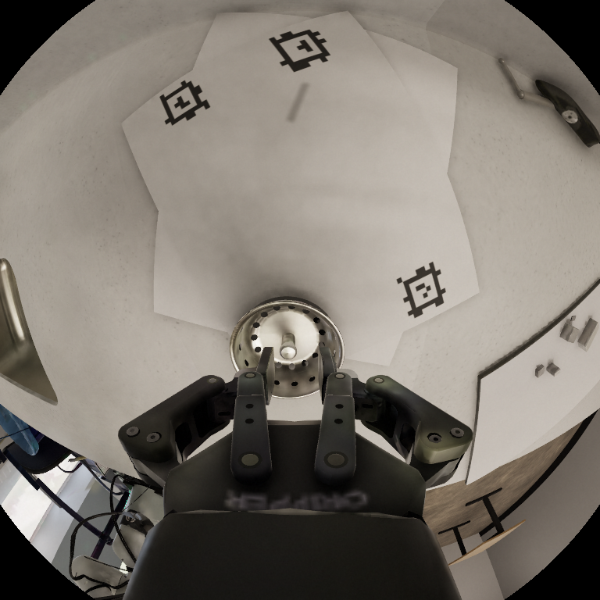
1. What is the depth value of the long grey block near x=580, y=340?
Roughly 198 millimeters from the viewpoint.
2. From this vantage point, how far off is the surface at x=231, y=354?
Looks like 171 millimeters.
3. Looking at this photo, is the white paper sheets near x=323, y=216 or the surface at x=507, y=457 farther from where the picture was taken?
The surface at x=507, y=457 is further.
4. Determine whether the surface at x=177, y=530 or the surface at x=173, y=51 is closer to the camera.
The surface at x=177, y=530.
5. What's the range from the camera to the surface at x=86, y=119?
Estimated at 133 millimeters.
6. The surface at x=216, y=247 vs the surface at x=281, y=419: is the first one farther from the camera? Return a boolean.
False
